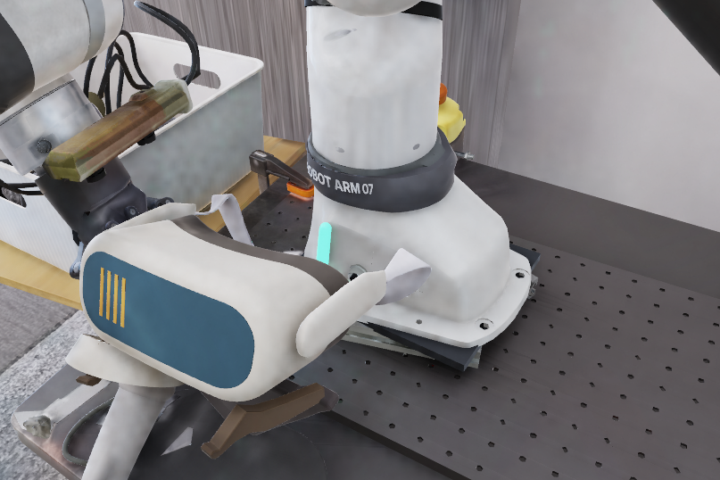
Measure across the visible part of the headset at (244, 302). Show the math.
Actual size ≈ 18.1 cm
Edge pixels: (84, 251), (345, 334)
Apparent size = √((345 − 84)² + (334 − 251)²) = 274 px
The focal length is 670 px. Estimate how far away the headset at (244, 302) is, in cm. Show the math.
Depth = focal length × actual size / apparent size = 670 × 18.1 / 274 = 44.3 cm
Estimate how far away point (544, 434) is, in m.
0.546
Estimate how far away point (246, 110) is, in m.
0.969
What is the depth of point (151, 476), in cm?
55.0
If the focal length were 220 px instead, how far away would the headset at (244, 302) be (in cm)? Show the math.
Depth = focal length × actual size / apparent size = 220 × 18.1 / 274 = 14.5 cm
